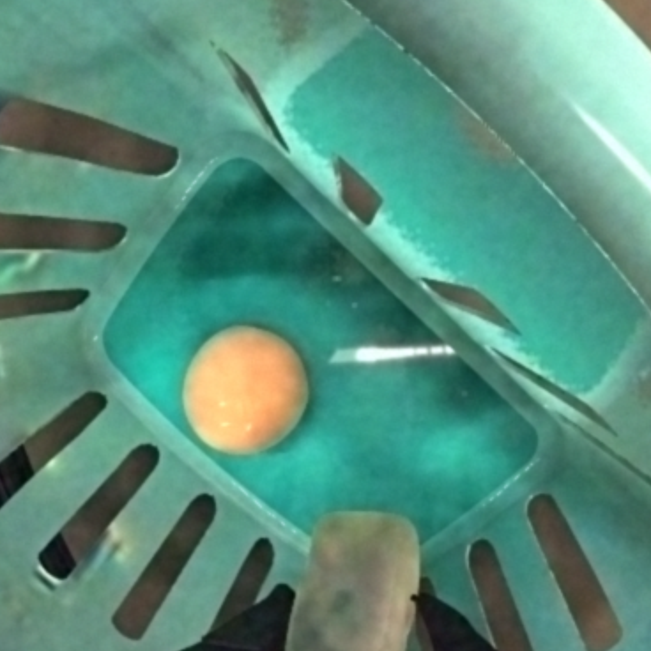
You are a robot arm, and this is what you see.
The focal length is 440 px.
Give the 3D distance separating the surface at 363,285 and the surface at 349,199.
0.030 m
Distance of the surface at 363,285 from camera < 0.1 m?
no
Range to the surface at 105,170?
0.115 m
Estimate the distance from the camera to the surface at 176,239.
0.155 m
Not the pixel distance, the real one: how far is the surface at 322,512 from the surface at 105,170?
0.150 m
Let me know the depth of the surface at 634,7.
0.103 m
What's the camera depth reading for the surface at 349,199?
0.143 m
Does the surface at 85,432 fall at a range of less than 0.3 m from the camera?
yes
